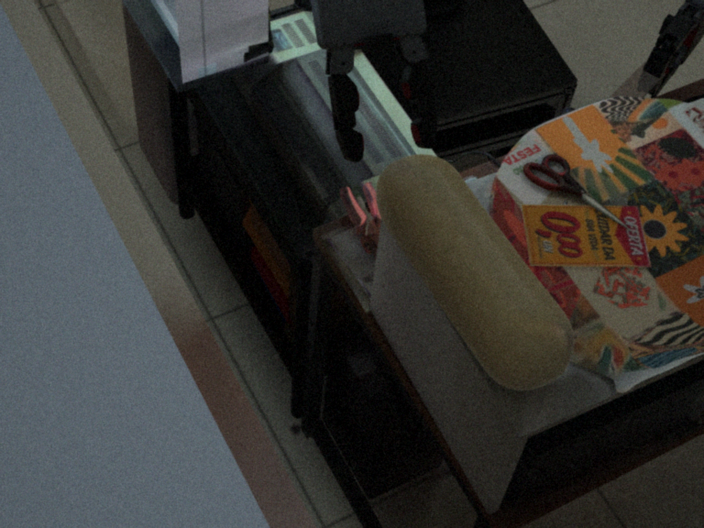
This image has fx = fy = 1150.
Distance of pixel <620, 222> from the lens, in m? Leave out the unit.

1.75

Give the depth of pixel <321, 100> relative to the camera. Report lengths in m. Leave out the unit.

2.31

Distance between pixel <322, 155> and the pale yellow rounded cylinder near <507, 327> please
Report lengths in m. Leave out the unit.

0.87

